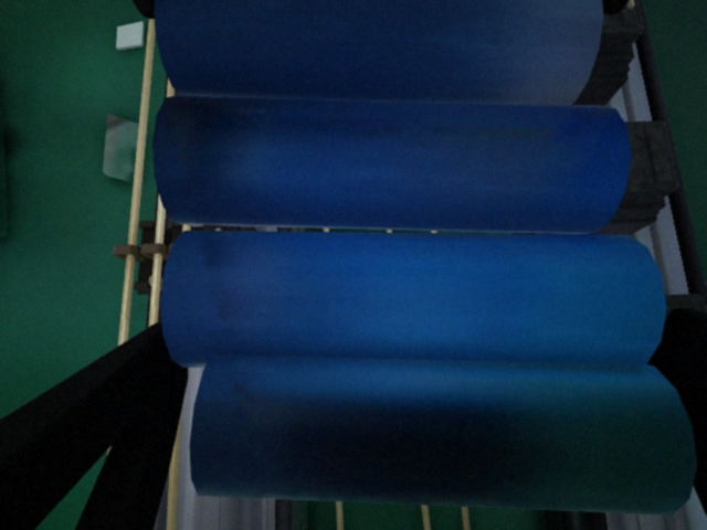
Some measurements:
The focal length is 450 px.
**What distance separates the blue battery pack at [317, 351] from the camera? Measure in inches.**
2.9 inches

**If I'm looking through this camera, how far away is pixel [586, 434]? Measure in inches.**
2.6 inches

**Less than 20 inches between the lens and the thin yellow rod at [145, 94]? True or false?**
true

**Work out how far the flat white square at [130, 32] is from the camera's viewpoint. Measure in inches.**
10.2 inches

